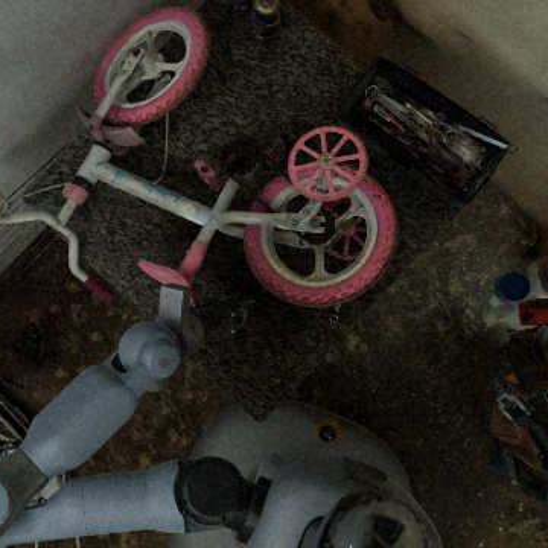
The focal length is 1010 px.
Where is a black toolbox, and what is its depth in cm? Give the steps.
Position in the image: (393, 76)
Endpoints: (355, 82), (490, 178)
Size in pixels = √((490 - 355)² + (178 - 82)²) = 166 px
Real size ≈ 31.9 cm
Depth = focal length × real size / size in pixels = 1010 × 31.9 / 166 = 194.1 cm
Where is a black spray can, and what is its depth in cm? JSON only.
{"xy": [265, 22], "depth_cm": 196.2}
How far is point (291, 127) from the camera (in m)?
2.07
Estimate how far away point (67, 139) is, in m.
2.42
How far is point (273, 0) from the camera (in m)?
1.93
